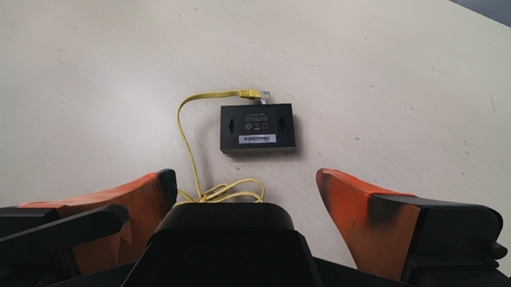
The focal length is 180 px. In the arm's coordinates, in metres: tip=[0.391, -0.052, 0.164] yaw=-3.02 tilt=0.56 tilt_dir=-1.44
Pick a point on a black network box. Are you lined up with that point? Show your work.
Black network box: at (271, 121)
Going straight down, the gripper lands at: (252, 185)
Offset right in the picture ≈ 0.023 m
Offset up in the picture ≈ 0.069 m
Picture right, in the arm's axes = (cos(yaw), sin(yaw)) = (cos(-3.02), sin(-3.02)) = (-0.993, -0.121)
Picture up, in the arm's axes = (-sin(yaw), cos(yaw)) = (0.121, -0.993)
Move = offset right × picture right + offset up × picture up = 0.023 × (-0.993, -0.121) + 0.069 × (0.121, -0.993) = (-0.014, -0.071) m
Goal = tip + move = (0.391, -0.052) + (-0.014, -0.071) = (0.377, -0.123) m
Distance to move = √((-0.014)² + (-0.071)²) = 0.072 m
Lined up (within 0.02 m)? 0.072 ≥ 0.02, so no
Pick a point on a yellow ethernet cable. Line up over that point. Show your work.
Yellow ethernet cable: at (259, 92)
Going straight down, the gripper lands at: (252, 185)
Offset right in the picture ≈ 0.009 m
Offset up in the picture ≈ 0.112 m
Picture right, in the arm's axes = (cos(yaw), sin(yaw)) = (cos(-3.02), sin(-3.02)) = (-0.993, -0.121)
Picture up, in the arm's axes = (-sin(yaw), cos(yaw)) = (0.121, -0.993)
Move = offset right × picture right + offset up × picture up = 0.009 × (-0.993, -0.121) + 0.112 × (0.121, -0.993) = (0.005, -0.112) m
Goal = tip + move = (0.391, -0.052) + (0.005, -0.112) = (0.396, -0.164) m
Distance to move = √(0.005² + (-0.112)²) = 0.112 m
Lined up to begin with (within 0.02 m)? 0.112 ≥ 0.02, so no
